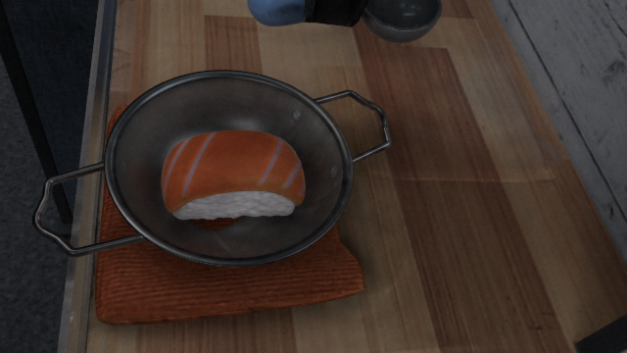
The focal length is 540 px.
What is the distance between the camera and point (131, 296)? 0.20 m
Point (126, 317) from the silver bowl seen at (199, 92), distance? 0.10 m
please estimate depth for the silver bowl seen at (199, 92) 0.24 m
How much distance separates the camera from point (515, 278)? 0.25 m
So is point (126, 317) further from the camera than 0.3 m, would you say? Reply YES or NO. NO
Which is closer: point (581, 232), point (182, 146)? point (182, 146)
